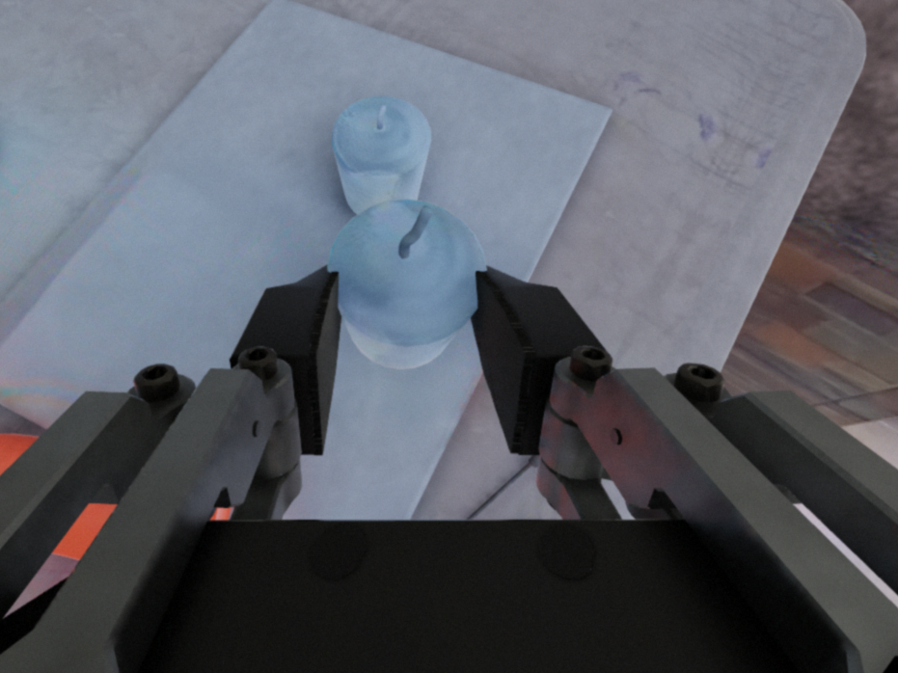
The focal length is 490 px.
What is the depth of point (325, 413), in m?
0.088
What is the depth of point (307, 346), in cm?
7.8
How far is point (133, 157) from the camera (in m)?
0.231
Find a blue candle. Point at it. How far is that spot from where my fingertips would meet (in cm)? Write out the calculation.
Where the fingertips would meet: at (404, 270), depth ≈ 13.4 cm
Blue candle: at (420, 249), depth ≈ 10.9 cm
Ahead = object depth - fingertip depth = 10.9 - 13.4 = -2.5 cm
Right of the fingertips ≈ 0.2 cm
Down from the fingertips ≈ -0.4 cm
Distance = √(ahead² + right² + down²) = √((-2.5)² + 0.2² + (-0.4)²) = 2.5 cm
